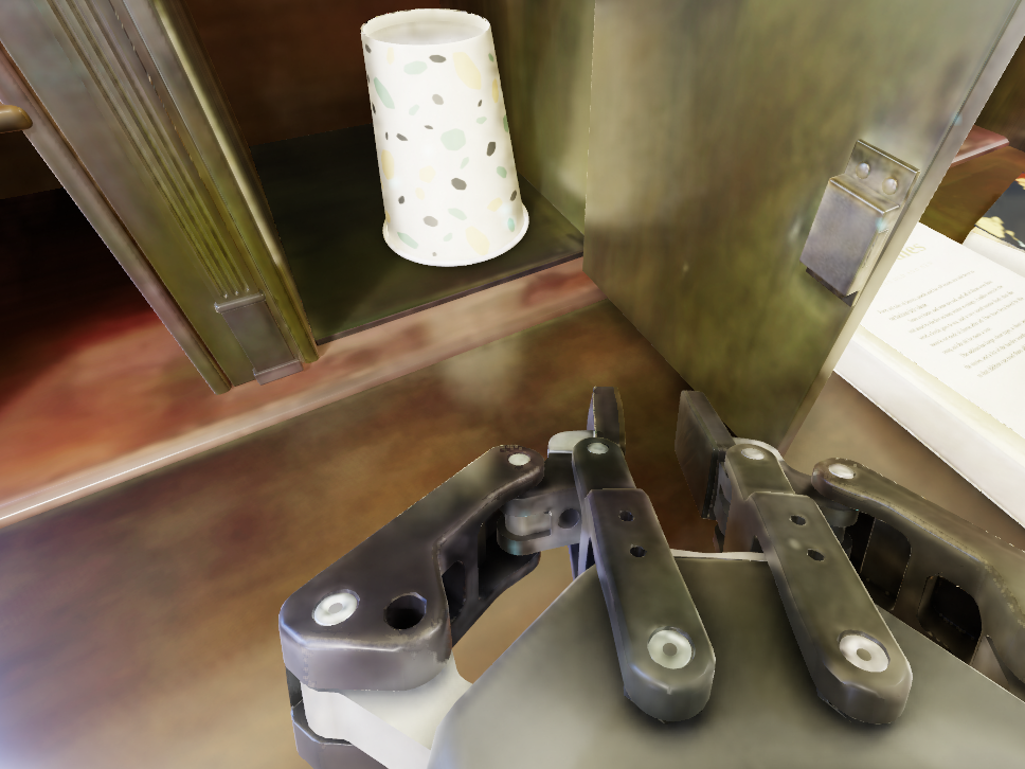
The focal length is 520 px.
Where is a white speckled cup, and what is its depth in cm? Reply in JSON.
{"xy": [425, 159], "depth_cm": 26.0}
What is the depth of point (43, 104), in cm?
14.8
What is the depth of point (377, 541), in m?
0.088
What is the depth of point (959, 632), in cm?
10.2
